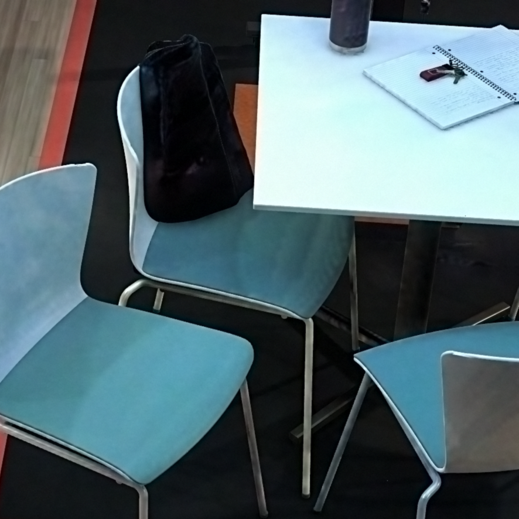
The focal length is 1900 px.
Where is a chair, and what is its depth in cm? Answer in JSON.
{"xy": [157, 403], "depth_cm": 364.7}
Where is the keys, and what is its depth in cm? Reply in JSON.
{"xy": [434, 72], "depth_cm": 411.6}
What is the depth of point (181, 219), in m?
4.137
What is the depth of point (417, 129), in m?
3.974
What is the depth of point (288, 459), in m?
4.243
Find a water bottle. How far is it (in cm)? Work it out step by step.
Position in the image: (352, 19)
Endpoints: (329, 24), (368, 28)
Size in the image = sqrt((368 - 329)**2 + (28 - 24)**2) = 39 px
Actual size ~ 8.6 cm
Depth = focal length * actual size / size in the image = 1900 * 8.6 / 39 = 419.0 cm
